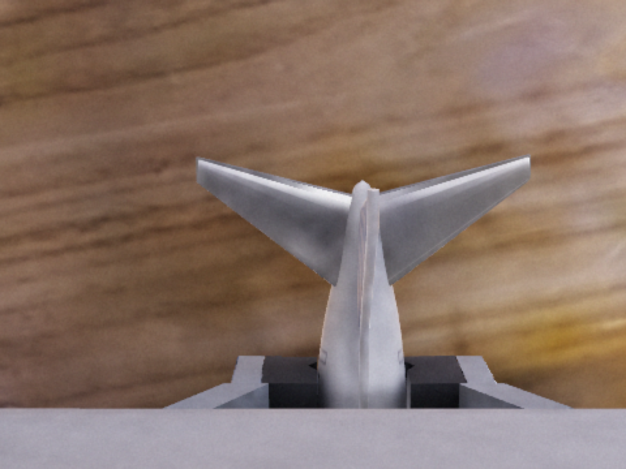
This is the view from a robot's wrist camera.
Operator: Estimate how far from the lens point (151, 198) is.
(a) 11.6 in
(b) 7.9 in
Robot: b
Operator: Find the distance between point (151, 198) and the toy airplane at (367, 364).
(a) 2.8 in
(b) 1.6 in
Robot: a
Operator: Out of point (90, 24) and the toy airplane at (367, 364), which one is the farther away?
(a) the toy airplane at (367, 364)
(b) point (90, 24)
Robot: b
